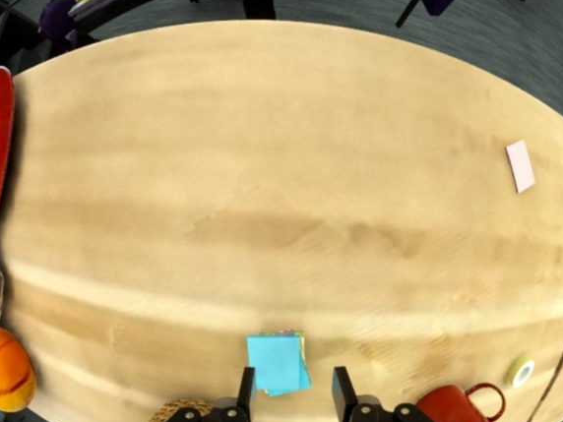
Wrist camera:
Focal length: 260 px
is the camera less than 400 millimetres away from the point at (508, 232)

Yep

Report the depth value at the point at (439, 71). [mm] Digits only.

200

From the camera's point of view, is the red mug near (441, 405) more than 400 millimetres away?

Nope

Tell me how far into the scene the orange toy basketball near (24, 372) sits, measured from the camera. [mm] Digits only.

184

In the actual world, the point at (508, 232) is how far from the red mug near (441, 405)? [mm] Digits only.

196

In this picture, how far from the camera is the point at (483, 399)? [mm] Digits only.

213

